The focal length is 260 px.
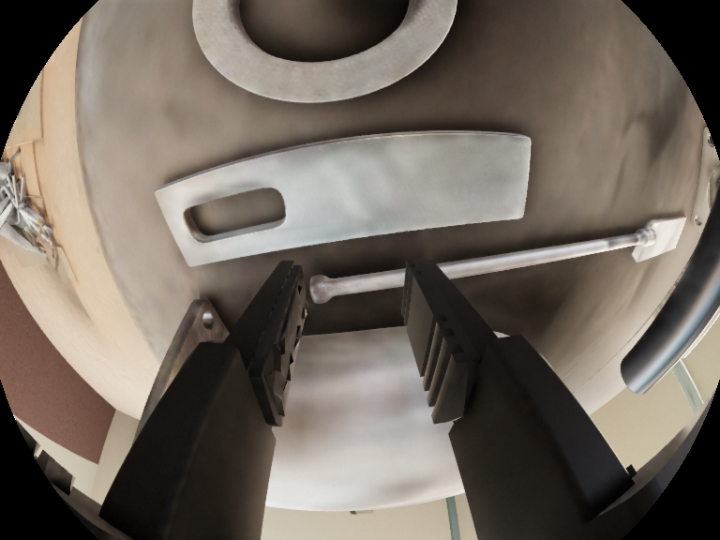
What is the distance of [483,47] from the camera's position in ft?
0.21

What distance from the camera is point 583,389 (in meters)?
0.32

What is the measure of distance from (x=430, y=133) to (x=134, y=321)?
233 millimetres

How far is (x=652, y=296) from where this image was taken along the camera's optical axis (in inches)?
6.58

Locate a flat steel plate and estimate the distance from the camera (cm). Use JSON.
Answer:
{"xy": [470, 167], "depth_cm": 8.8}

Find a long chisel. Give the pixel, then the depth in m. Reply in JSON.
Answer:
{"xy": [647, 236], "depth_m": 0.101}

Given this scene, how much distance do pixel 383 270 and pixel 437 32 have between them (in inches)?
4.10

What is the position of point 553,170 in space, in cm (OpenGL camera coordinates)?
(9.2, 4.7, -9.3)

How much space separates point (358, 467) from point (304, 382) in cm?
3.8

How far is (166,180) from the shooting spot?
0.09 metres

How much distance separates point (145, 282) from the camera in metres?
0.12

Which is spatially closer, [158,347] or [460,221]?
[460,221]

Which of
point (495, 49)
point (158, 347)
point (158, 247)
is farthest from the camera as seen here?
point (158, 347)

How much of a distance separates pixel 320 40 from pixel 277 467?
152 mm

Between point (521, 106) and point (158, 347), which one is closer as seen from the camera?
point (521, 106)

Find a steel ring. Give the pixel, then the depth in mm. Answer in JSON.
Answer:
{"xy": [385, 61], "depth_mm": 62}

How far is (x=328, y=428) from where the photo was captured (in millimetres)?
78

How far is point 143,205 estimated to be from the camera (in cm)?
9.5

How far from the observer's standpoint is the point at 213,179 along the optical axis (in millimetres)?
86

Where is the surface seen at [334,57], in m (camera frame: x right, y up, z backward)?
(-0.009, 0.073, -0.068)
